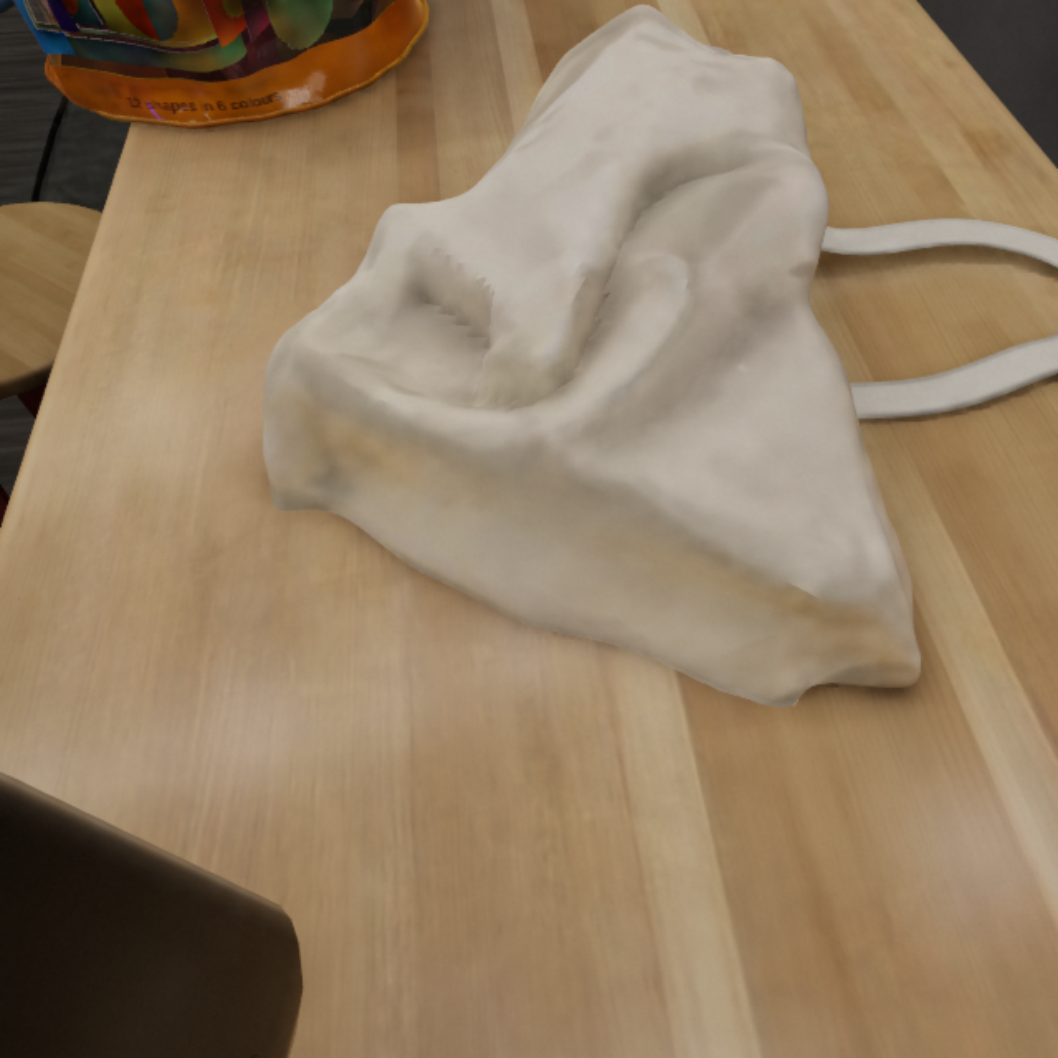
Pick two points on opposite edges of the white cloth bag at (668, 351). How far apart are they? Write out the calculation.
True size ≈ 27.7 cm
Endpoints: (542, 629), (794, 77)
Size in pixels = sqrt((794 - 542)^2 + (629 - 77)^2) = 607 px
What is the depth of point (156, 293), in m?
0.468
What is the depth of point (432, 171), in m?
0.531
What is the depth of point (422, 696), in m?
0.323
